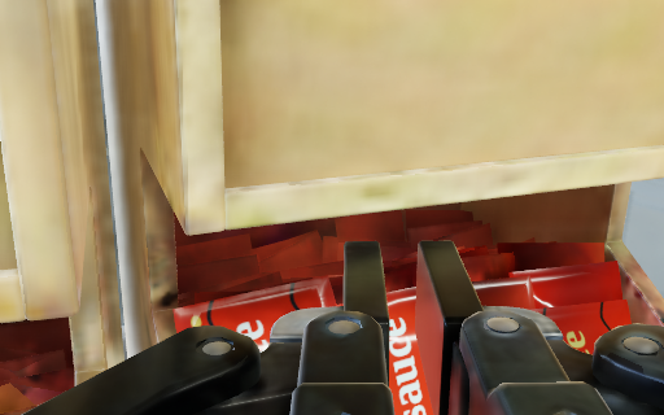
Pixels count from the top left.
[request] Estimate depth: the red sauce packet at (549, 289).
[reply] Depth: 24.5 centimeters.
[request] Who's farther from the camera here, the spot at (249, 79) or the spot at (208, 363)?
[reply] The farther one is the spot at (249, 79).
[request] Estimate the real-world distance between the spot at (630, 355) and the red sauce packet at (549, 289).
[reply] 14.7 centimeters
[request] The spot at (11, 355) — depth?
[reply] Somewhere near 22.0 centimeters.
